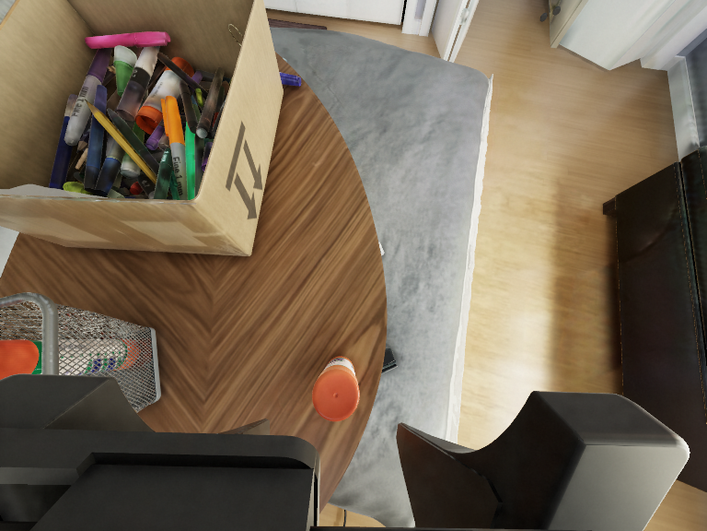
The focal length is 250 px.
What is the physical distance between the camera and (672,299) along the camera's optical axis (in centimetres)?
95.6

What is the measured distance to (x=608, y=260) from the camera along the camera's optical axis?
1.289 m

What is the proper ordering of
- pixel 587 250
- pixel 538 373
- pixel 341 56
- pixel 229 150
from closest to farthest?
1. pixel 229 150
2. pixel 341 56
3. pixel 538 373
4. pixel 587 250

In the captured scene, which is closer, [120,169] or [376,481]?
[120,169]

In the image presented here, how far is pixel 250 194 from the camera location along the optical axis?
0.828ft

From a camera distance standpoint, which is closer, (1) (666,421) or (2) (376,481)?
(2) (376,481)

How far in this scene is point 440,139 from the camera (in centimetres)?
92.3

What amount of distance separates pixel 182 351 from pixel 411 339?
1.954 feet

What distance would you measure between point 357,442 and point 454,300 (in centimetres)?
62.6

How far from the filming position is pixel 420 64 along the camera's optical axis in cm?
104.9

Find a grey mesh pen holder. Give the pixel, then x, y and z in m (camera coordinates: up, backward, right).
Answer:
(51, 348), at (-0.046, -0.139, -0.168)

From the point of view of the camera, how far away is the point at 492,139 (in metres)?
1.510

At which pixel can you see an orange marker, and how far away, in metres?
(170,110), 0.245 metres

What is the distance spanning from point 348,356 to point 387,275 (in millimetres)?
545

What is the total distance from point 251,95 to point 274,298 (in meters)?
0.193

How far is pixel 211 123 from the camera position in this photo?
24.4cm

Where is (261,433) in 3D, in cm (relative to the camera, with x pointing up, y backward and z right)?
(-8.4, -12.6, -4.6)

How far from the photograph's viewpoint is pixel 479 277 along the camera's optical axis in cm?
125.8

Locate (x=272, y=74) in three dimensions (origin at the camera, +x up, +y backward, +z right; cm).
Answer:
(21.5, -28.2, -9.2)
